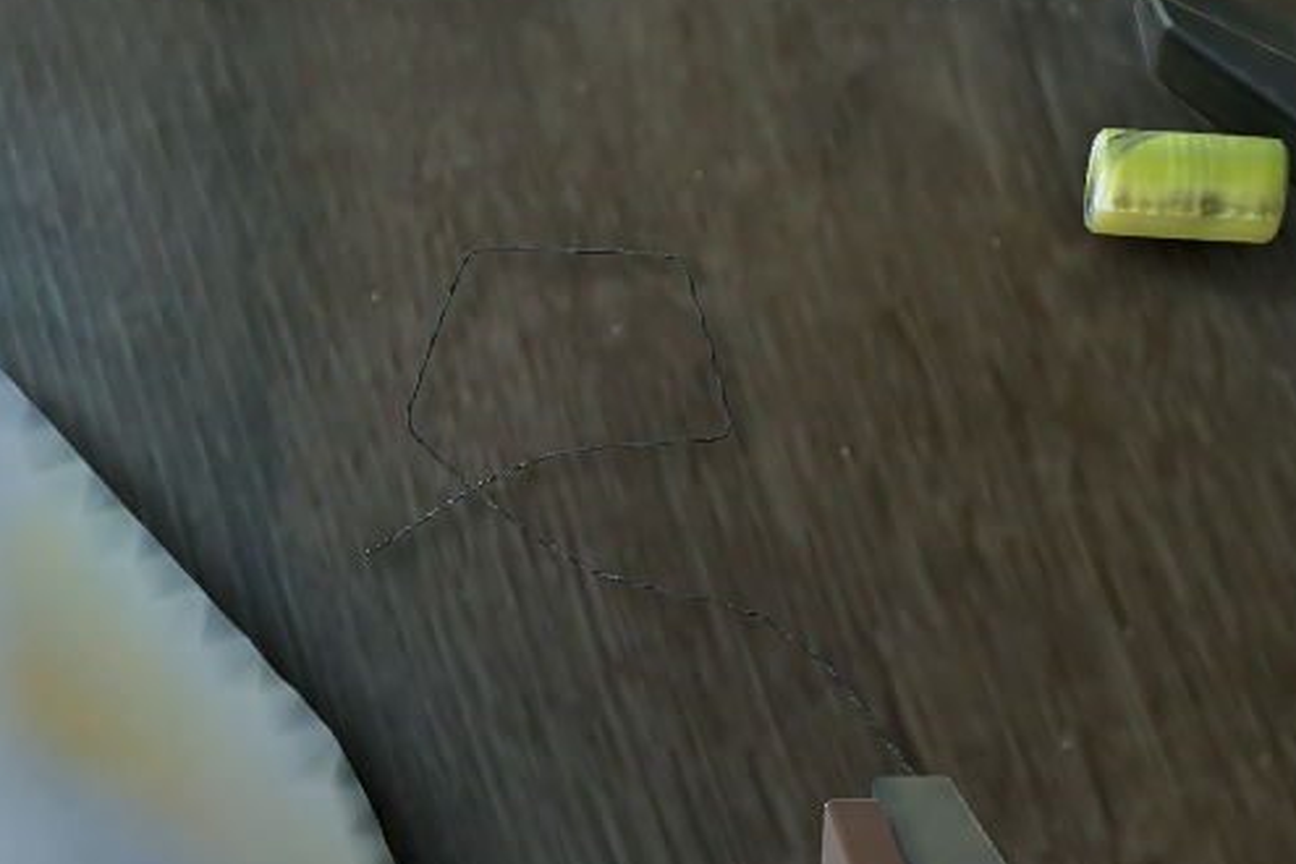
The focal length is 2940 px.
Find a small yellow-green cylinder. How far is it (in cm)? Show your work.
Position in the image: (1208, 197)
Edges: (1087, 180), (1287, 191)
Size in the image = √((1287 − 1087)² + (191 − 180)²) = 200 px
Physical size ≈ 2.5 cm
Depth = focal length × physical size ÷ size in the image = 2940 × 2.5 ÷ 200 = 36.8 cm
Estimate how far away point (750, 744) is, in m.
0.357
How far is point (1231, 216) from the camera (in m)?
0.360
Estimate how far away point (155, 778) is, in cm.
35.3
